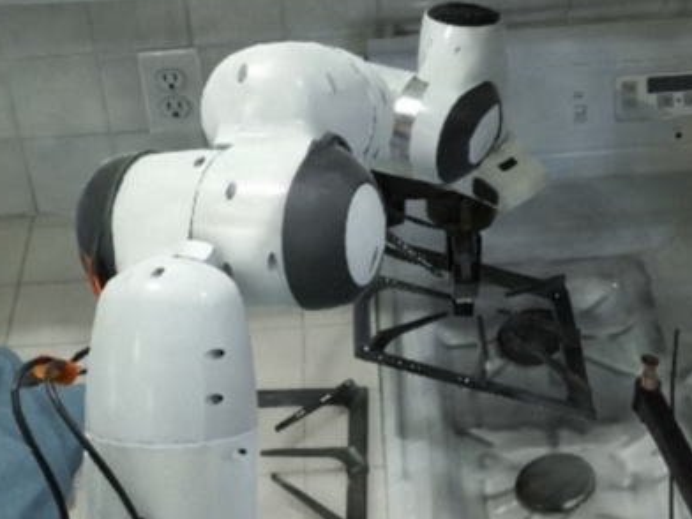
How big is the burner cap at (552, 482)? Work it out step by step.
Actual span ≈ 7.8 cm
Endpoints: (515, 482), (594, 482)
Span in the image = 594 − 515 = 79 px
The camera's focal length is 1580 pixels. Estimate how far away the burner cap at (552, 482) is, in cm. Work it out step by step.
Distance from the camera = focal length × actual span ÷ span in the image = 1580 × 7.8 ÷ 79 = 156.0 cm
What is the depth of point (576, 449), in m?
1.635
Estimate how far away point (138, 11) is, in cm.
179.9
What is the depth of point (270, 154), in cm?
105.3
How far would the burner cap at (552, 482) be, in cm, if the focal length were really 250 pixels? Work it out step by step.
Distance from the camera = focal length × actual span ÷ span in the image = 250 × 7.8 ÷ 79 = 24.7 cm
